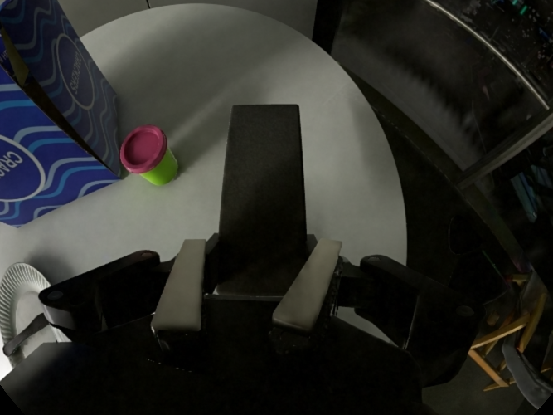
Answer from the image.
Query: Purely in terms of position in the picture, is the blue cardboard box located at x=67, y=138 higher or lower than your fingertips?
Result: Higher
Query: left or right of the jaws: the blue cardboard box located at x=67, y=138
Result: Left
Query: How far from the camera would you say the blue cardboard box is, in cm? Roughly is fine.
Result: 16 centimeters
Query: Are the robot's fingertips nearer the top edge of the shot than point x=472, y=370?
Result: Yes
